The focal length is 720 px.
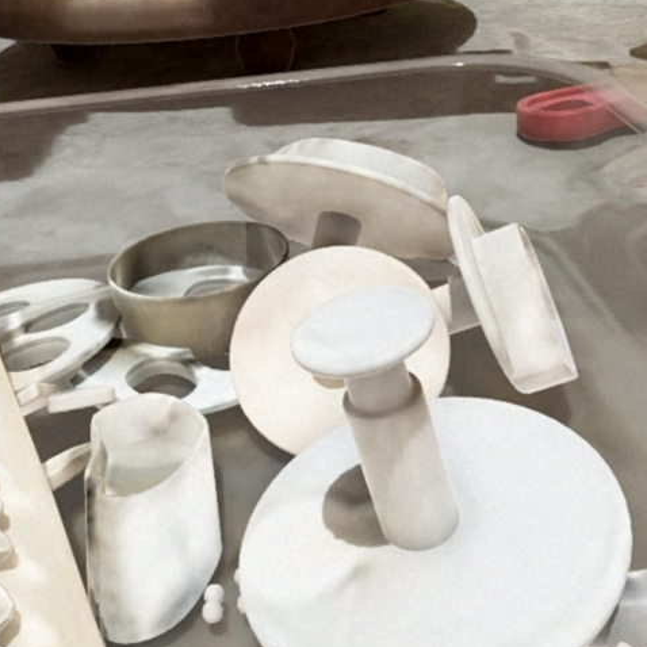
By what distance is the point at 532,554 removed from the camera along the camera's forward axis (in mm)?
92

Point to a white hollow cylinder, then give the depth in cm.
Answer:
(146, 584), 10.4 cm

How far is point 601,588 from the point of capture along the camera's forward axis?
0.281 feet

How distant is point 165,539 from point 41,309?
77mm

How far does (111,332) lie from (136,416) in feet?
0.088

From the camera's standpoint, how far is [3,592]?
0.084 m

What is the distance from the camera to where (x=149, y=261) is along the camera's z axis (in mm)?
176

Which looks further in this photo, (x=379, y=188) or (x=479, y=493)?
(x=379, y=188)

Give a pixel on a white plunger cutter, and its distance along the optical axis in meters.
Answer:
(498, 509), 0.100 meters

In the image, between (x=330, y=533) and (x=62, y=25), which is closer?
(x=330, y=533)

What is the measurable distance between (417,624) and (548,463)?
31 millimetres

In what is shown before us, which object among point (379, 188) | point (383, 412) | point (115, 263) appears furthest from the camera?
point (115, 263)

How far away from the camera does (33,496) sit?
107 mm

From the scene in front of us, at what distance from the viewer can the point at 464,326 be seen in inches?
5.38

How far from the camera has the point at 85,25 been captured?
28.9cm

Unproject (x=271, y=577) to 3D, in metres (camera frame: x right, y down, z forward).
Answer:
(-0.007, 0.035, 0.101)

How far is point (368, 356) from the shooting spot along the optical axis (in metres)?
0.079

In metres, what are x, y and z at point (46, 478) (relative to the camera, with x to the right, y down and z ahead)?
(-0.045, 0.025, 0.117)

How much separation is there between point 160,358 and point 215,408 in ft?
0.070
